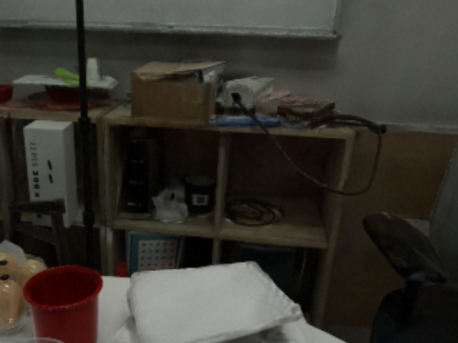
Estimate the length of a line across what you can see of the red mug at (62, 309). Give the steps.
Actual size: about 7.7 cm
Opposite edges: (30, 307), (98, 313)
Apparent size = sqrt((98 - 30)^2 + (313 - 307)^2) = 68 px
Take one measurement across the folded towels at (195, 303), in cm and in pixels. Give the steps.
Actual size: about 17.0 cm
Opposite edges: (135, 321), (273, 281)
Apparent size = sqrt((273 - 135)^2 + (321 - 281)^2) = 144 px
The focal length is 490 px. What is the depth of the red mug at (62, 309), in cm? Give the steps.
Distance = focal length * actual size / apparent size = 490 * 7.7 / 68 = 55.5 cm
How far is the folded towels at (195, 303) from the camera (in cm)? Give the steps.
Distance = focal length * actual size / apparent size = 490 * 17.0 / 144 = 57.8 cm
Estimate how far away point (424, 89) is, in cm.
154.2
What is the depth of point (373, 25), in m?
1.494
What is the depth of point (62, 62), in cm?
170.2
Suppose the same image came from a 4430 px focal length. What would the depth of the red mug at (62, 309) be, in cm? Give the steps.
Distance = focal length * actual size / apparent size = 4430 * 7.7 / 68 = 501.6 cm
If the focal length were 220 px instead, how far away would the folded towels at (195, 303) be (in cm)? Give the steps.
Distance = focal length * actual size / apparent size = 220 * 17.0 / 144 = 26.0 cm
